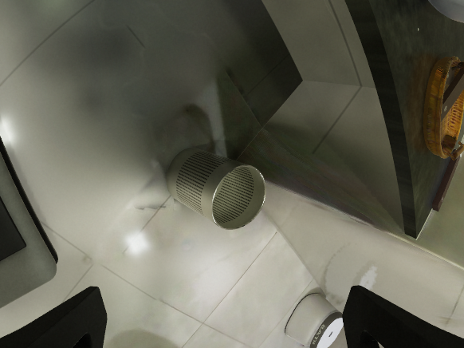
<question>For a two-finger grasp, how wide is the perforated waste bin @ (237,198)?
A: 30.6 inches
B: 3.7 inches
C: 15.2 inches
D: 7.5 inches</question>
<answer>D: 7.5 inches</answer>
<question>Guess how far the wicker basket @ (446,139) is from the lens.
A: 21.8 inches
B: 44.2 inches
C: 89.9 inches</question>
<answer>A: 21.8 inches</answer>
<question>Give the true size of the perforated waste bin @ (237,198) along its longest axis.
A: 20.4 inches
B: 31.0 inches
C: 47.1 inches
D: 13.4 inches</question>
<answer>D: 13.4 inches</answer>
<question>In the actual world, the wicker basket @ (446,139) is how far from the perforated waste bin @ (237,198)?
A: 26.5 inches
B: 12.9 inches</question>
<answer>A: 26.5 inches</answer>
